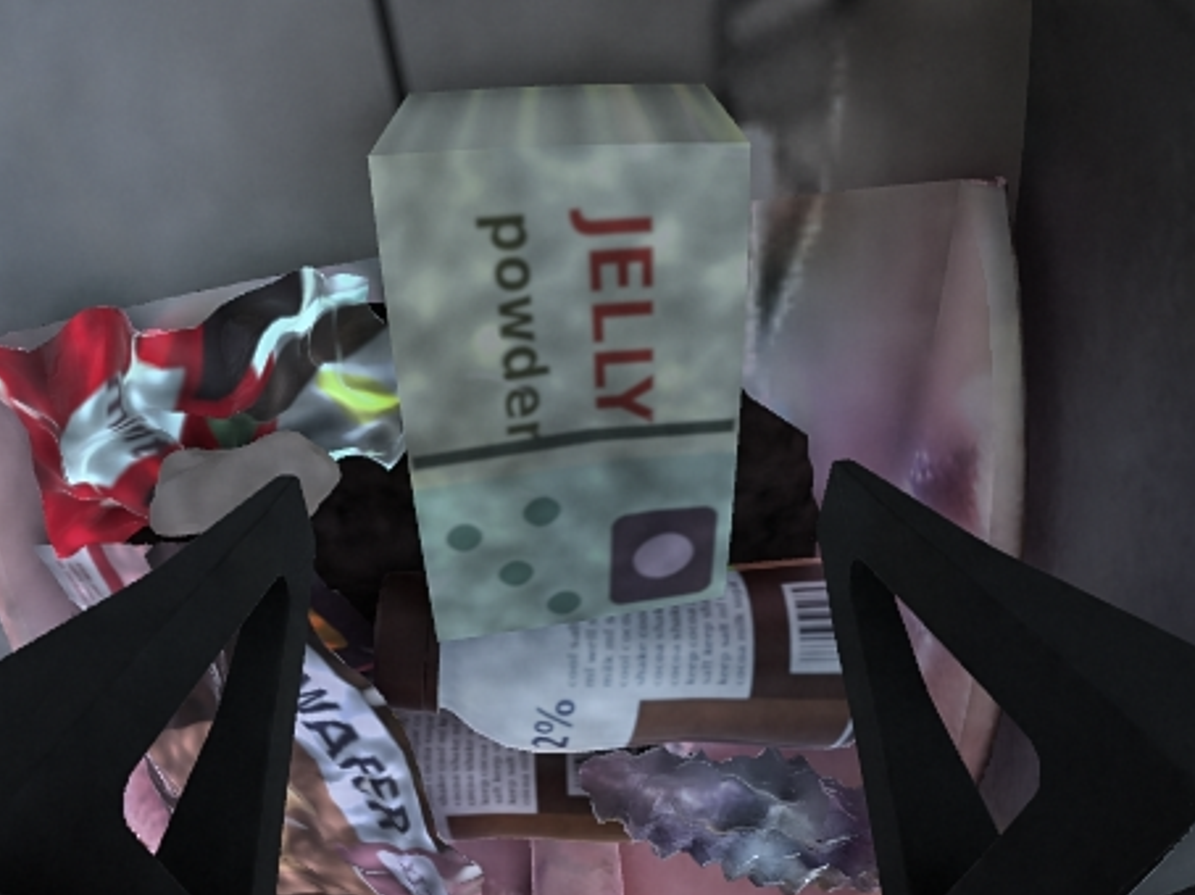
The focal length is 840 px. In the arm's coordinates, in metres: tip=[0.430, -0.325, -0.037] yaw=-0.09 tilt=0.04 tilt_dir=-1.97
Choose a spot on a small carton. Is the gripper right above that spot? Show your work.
Small carton: at (554, 351)
Where the gripper would land: (562, 367)
Gap right in the picture ≈ -0.002 m
Gap up in the picture ≈ 0.004 m
Picture right, in the arm's axes = (cos(yaw), sin(yaw)) = (cos(-0.09), sin(-0.09)) = (0.996, -0.090)
Picture up, in the arm's axes = (-sin(yaw), cos(yaw)) = (0.090, 0.996)
Move = gap right × picture right + gap up × picture up = -0.002 × (0.996, -0.090) + 0.004 × (0.090, 0.996) = (-0.002, 0.004) m
New position = tip + move = (0.430, -0.325) + (-0.002, 0.004) = (0.428, -0.321) m
Length of the move = √((-0.002)² + 0.004²) = 0.004 m
Lined up (within 0.02 m)? 0.004 < 0.02, so yes
